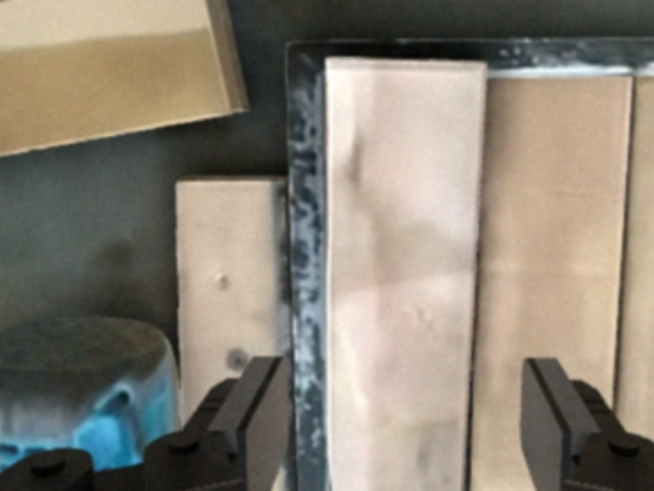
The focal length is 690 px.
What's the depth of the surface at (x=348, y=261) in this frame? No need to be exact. ~8 inches
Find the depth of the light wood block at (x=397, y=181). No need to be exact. ~8 inches
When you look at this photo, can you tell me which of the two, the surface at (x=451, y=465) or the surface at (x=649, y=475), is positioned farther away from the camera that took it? the surface at (x=451, y=465)
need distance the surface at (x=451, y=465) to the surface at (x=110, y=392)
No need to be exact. ~4 inches
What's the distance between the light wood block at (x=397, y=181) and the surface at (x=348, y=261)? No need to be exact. ~1 inch
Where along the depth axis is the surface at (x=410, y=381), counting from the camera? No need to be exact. ~9 inches
